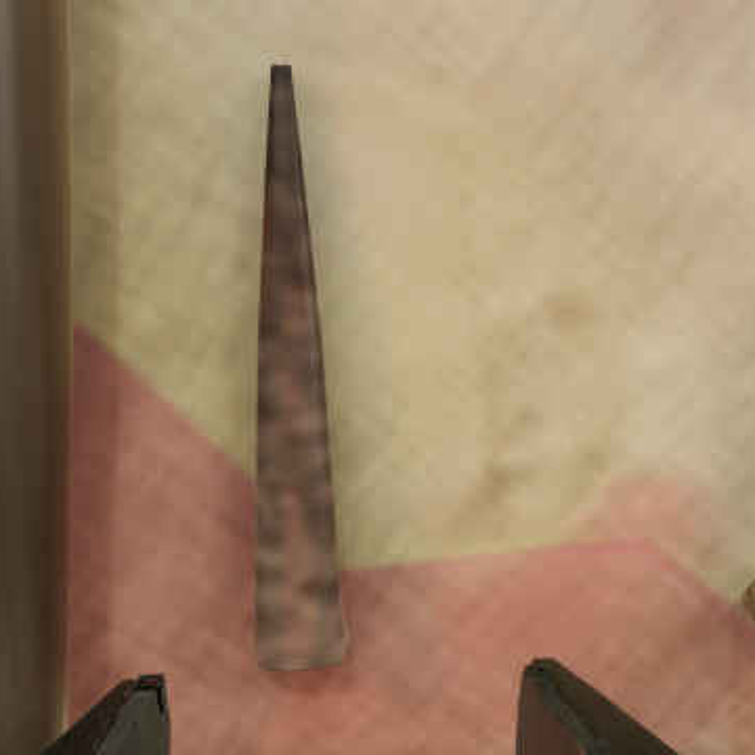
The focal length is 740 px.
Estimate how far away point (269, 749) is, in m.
0.14
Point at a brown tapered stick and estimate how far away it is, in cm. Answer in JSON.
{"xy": [298, 523], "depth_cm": 12.3}
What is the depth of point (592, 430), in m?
0.14
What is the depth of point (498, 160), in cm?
12.6
